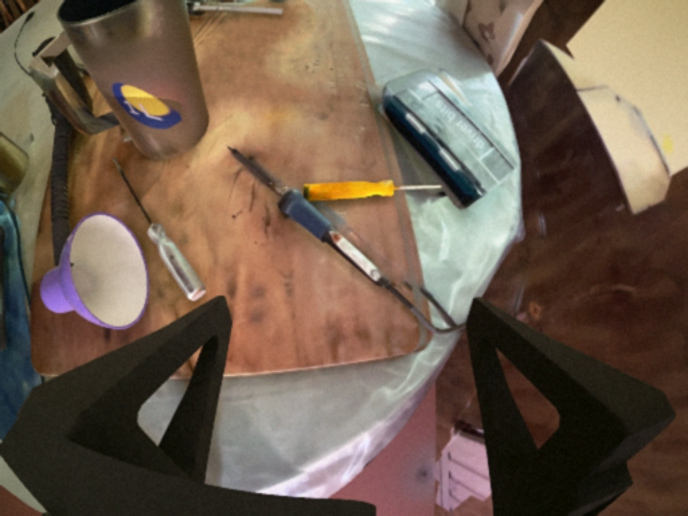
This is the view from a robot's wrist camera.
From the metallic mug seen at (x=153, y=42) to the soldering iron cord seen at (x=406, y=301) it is 13.1 inches.
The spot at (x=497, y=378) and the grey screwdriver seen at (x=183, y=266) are 11.0 inches apart.
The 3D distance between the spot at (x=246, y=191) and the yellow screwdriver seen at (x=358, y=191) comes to 4.7 inches.
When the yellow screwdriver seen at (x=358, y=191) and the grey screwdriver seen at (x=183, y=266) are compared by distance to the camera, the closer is the grey screwdriver.
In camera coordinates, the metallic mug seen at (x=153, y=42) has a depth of 7.4 inches.
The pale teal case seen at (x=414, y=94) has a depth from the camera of 15.4 inches.
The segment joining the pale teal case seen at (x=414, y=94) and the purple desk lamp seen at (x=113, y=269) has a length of 16.5 inches.
